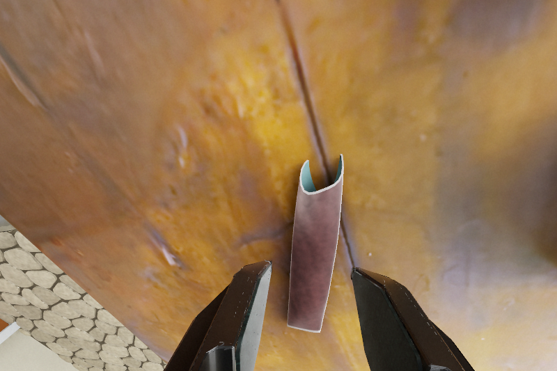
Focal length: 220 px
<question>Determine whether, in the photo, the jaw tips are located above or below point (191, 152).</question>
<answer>below</answer>
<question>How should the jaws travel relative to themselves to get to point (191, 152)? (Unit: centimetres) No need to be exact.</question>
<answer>left 5 cm, up 5 cm, forward 1 cm</answer>
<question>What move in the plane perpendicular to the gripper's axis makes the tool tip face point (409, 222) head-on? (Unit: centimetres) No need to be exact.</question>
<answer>right 4 cm, up 2 cm</answer>
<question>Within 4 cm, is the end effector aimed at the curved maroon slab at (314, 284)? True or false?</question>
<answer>true</answer>
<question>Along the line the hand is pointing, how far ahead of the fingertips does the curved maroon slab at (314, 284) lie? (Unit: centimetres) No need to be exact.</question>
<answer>roughly 1 cm</answer>
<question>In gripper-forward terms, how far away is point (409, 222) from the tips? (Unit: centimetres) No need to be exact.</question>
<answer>roughly 1 cm</answer>
